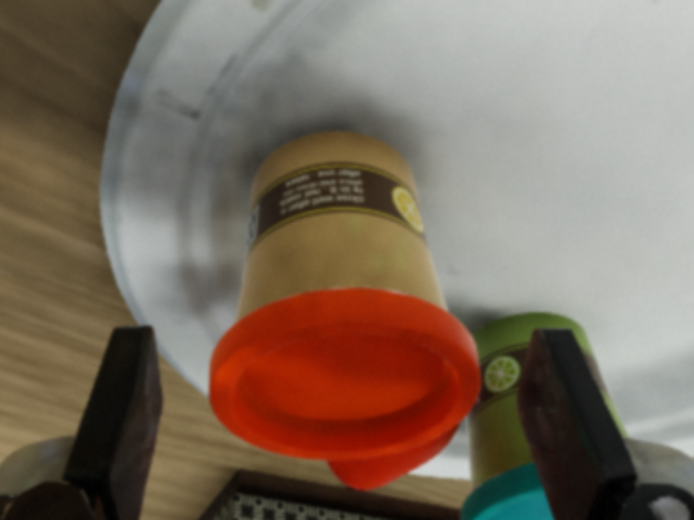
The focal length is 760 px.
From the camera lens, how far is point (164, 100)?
0.133 metres

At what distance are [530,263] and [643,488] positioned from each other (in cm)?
9.6

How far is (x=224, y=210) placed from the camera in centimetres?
17.2

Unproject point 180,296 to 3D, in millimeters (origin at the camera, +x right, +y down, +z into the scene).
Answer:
(-39, 8, 175)

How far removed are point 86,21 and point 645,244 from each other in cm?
14.2

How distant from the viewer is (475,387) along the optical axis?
0.141 m

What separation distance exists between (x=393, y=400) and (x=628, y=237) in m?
0.080

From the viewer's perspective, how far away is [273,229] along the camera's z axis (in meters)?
0.150

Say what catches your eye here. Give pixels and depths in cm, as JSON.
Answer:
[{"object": "black patterned box", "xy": [420, 511], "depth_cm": 31.1}]

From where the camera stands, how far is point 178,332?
18.5 cm

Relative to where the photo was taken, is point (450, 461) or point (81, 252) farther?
point (450, 461)

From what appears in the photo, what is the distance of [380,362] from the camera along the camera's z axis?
5.65 inches

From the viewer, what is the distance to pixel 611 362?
0.238 m

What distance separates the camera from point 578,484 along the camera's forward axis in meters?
0.122

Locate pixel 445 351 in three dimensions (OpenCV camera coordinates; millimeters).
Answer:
(17, 16, 132)

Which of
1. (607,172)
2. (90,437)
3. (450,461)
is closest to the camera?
(90,437)

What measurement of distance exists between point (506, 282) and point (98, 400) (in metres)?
0.119
